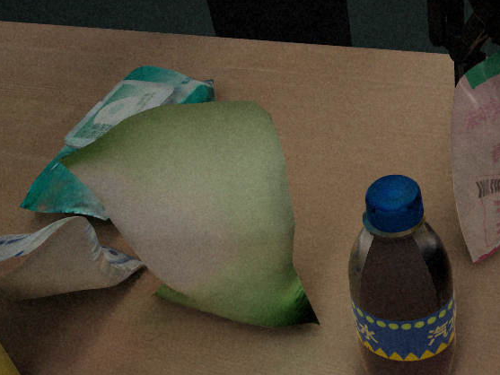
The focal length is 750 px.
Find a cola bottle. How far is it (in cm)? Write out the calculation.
Location: (388, 276)
Edge pixels: (351, 304), (454, 294)
Span in the image = sqrt((454 - 351)^2 + (304 - 294)^2) = 103 px
Real span: about 6.1 cm
Depth = focal length * real span / span in the image = 750 * 6.1 / 103 = 44.4 cm
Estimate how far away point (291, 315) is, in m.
0.514
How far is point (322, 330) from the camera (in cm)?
53.3
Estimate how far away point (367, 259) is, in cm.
41.1
